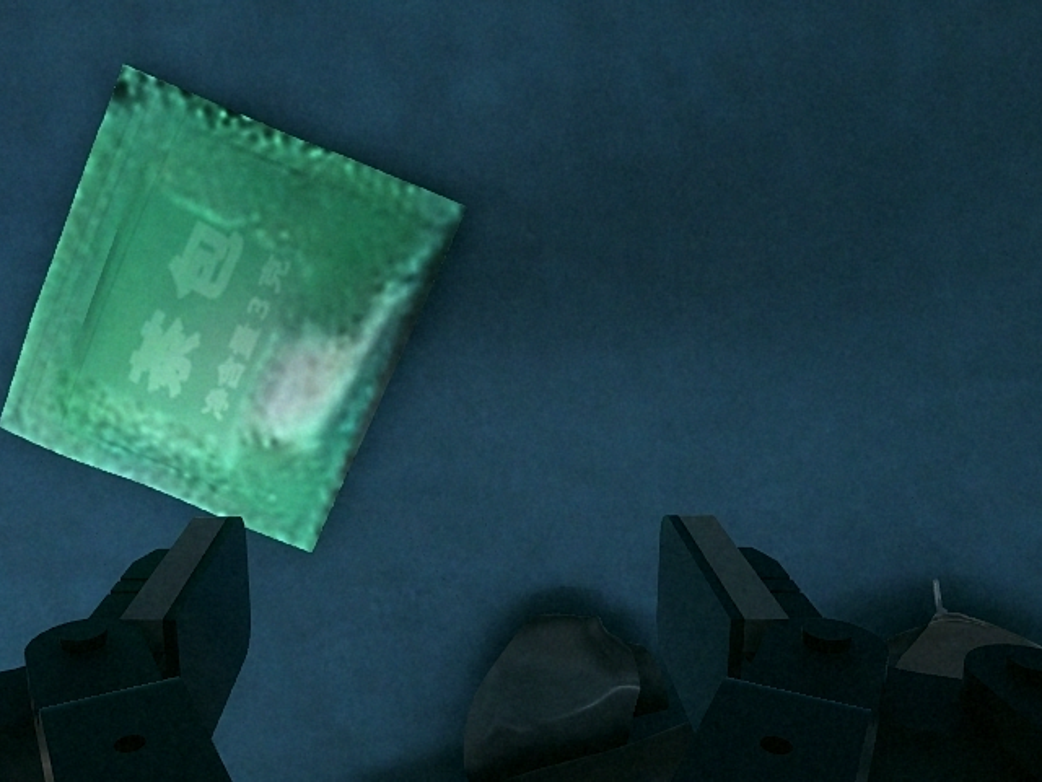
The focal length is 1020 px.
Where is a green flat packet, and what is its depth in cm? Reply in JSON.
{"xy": [269, 372], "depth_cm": 24.5}
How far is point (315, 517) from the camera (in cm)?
26.2
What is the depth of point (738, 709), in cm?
8.5
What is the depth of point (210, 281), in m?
0.241
